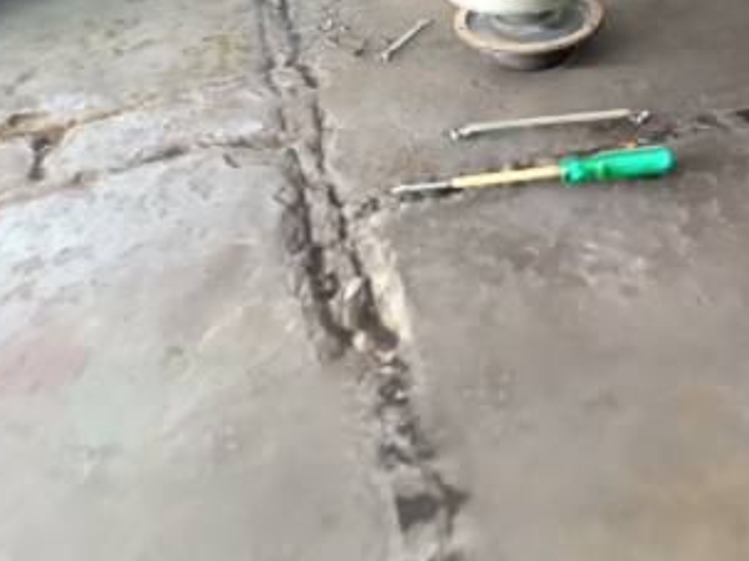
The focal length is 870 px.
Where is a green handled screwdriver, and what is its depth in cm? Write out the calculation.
Location: (661, 159)
Edges: (393, 191), (674, 156)
Size in the image = sqrt((674 - 393)^2 + (191 - 156)^2) = 283 px
Actual size ≈ 21.6 cm
Depth = focal length * actual size / size in the image = 870 * 21.6 / 283 = 66.4 cm
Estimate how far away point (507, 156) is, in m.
0.709
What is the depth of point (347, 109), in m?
0.796
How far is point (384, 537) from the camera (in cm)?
45.4
